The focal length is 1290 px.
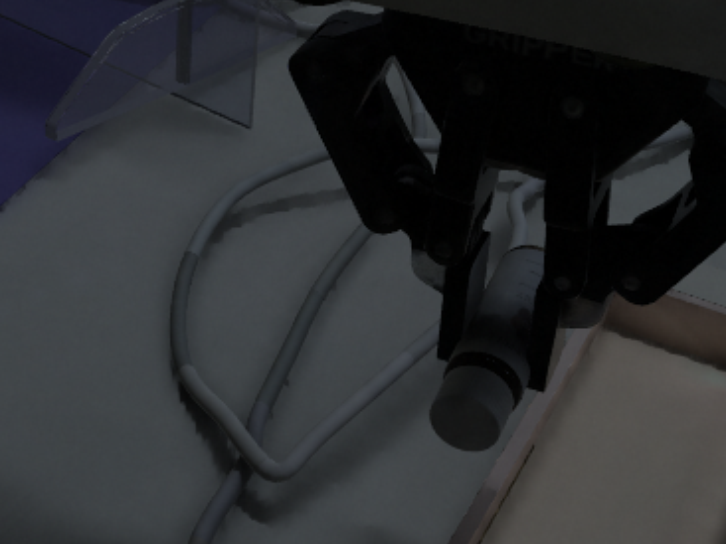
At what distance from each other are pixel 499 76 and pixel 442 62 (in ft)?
0.054

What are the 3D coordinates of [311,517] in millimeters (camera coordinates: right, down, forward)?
(-19, 91, 482)

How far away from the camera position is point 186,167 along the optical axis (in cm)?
65.9

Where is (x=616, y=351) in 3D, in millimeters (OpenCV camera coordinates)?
(110, 34, 564)

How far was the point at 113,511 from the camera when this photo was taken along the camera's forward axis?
478mm

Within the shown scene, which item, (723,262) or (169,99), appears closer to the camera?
(723,262)

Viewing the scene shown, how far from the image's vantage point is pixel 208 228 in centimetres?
59.8

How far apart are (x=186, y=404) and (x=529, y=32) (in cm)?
32.8

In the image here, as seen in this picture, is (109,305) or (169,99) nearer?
(109,305)

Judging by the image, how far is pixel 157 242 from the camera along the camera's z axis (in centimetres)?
60.8

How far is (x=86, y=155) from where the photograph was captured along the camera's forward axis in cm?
66.2

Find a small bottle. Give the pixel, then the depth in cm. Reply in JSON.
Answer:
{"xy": [483, 410], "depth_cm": 36.0}

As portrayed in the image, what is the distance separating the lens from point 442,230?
361mm

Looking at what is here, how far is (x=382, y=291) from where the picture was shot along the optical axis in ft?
1.936

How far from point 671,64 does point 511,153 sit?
0.398ft

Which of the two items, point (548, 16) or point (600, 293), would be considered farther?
point (600, 293)

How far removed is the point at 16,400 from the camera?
519mm

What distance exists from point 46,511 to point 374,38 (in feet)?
0.763
